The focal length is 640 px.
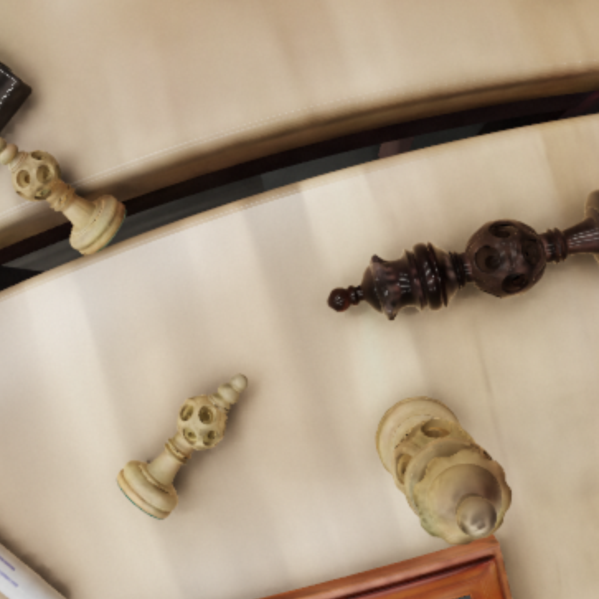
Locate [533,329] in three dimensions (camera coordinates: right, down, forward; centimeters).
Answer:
(9.9, 1.1, 26.0)

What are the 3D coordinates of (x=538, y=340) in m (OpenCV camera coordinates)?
(0.101, 0.015, 0.260)

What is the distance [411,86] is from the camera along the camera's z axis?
0.877 ft

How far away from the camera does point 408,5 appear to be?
0.881 feet

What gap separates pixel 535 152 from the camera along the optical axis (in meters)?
0.26

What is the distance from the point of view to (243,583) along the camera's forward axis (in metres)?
0.27

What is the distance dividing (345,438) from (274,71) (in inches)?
6.35

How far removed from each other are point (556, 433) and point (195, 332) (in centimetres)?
16.1

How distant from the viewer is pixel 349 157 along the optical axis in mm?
1263

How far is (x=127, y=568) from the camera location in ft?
0.89

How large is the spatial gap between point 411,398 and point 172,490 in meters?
0.11

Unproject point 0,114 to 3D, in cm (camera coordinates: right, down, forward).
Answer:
(-13.6, -8.9, 26.9)

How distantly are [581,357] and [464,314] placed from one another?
0.182 ft

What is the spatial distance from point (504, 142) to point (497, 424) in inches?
4.81

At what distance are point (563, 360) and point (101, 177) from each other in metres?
0.22

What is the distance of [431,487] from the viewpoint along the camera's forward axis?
157 mm

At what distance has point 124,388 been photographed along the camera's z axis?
0.894 ft

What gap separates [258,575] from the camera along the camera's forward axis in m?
0.27
